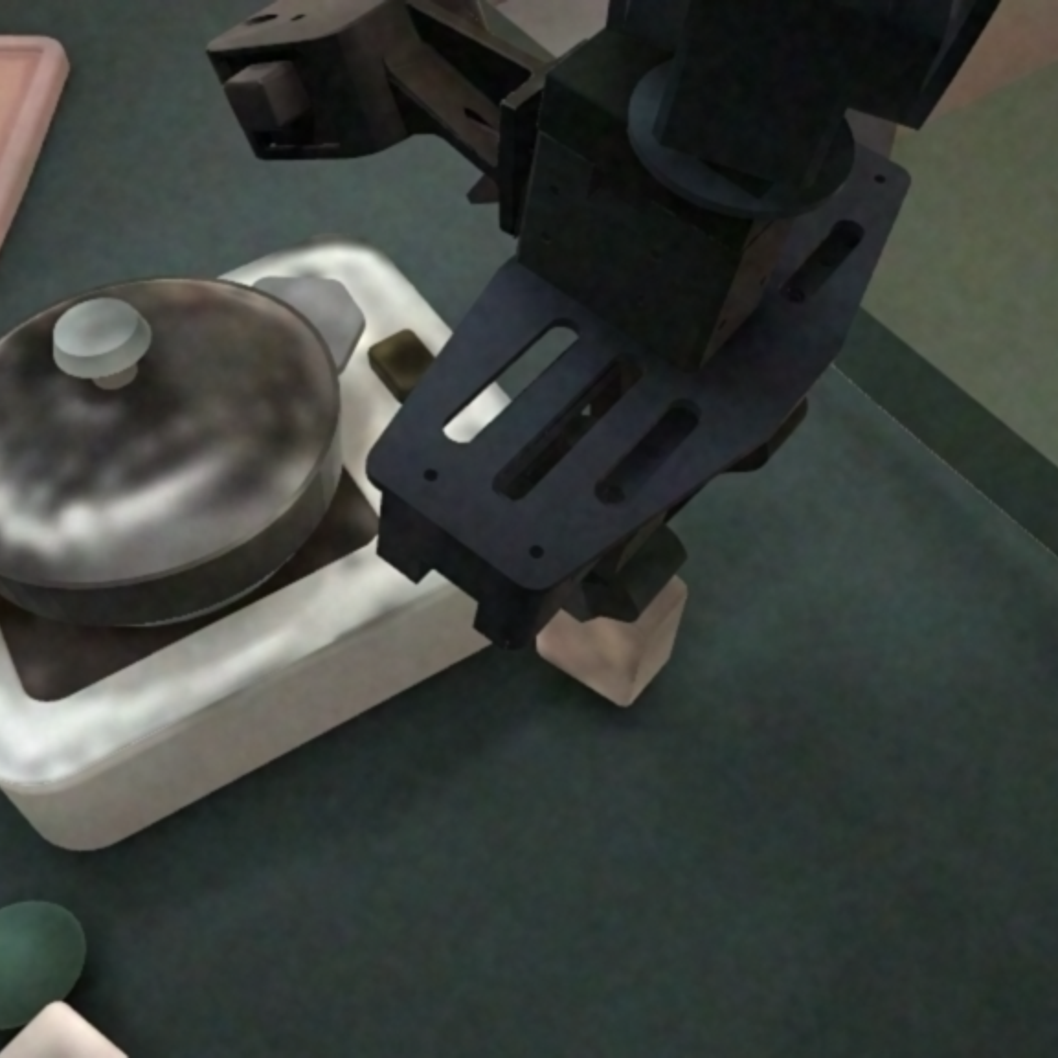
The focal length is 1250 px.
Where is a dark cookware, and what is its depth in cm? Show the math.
Position in the image: (125, 375)
Edge pixels: (85, 294), (176, 566)
Size in pixels = √((176 - 85)² + (566 - 294)²) = 287 px
Actual size ≈ 7.7 cm
Depth = focal length · actual size / size in pixels = 1250 · 7.7 / 287 = 33.5 cm
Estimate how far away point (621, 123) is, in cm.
21.8
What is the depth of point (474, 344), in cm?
24.7
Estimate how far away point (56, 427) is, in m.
0.33
